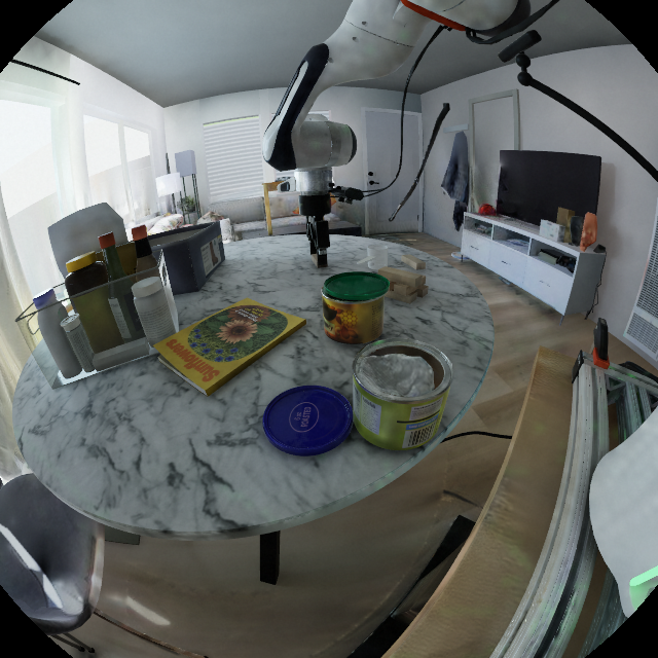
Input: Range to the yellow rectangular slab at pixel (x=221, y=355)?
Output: 34.7cm
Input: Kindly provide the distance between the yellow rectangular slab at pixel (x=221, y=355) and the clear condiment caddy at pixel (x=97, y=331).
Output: 19.3cm
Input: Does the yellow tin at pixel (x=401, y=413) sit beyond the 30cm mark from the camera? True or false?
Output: false
